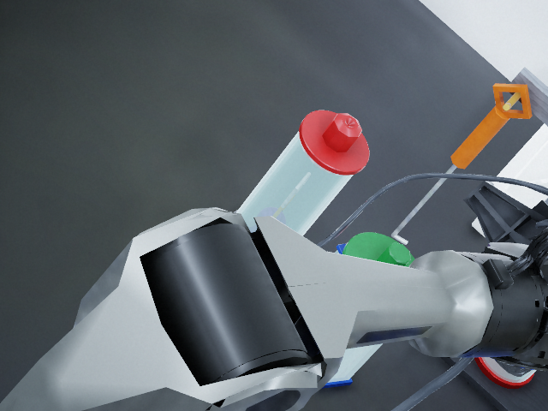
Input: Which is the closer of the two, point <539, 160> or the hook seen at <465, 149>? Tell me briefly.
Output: The hook seen at <465, 149> is closer to the camera.
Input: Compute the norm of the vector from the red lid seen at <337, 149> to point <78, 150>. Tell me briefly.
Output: Around 0.22 m.
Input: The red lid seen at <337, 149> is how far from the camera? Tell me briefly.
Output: Close to 1.35 m.
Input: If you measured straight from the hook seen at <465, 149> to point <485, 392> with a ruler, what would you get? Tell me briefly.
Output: About 0.24 m.
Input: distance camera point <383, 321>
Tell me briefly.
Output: Approximately 0.89 m.
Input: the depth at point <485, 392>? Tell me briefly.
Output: About 1.48 m.
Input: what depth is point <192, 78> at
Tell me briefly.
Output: That's 1.55 m.
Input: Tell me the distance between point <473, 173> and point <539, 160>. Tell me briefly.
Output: roughly 0.08 m
